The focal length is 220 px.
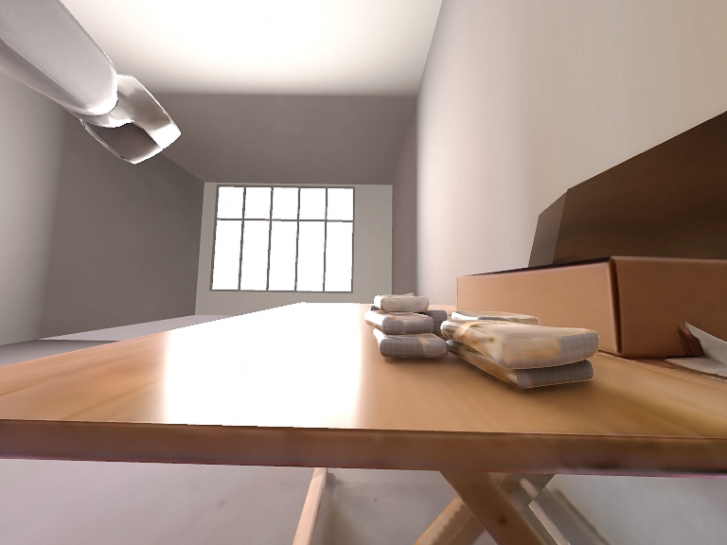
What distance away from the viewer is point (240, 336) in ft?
0.84

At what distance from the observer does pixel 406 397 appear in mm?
117

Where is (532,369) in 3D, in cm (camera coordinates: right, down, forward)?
(9.7, 5.6, 12.7)

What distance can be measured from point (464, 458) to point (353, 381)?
66mm

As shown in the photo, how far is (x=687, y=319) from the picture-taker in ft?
0.64

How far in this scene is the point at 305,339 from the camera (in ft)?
0.81

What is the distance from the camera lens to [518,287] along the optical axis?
32.2cm

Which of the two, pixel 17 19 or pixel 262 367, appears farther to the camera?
pixel 17 19

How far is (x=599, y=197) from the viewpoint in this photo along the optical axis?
18.58 inches

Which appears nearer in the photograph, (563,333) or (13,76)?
(563,333)

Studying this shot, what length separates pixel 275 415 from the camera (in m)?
0.10

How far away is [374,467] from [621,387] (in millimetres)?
158

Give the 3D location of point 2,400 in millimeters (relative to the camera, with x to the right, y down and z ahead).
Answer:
(-174, 62, 107)

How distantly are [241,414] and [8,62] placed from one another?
1.260 ft

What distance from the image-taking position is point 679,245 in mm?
328

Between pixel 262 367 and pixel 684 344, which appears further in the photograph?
pixel 684 344

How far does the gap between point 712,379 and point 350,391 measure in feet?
0.79
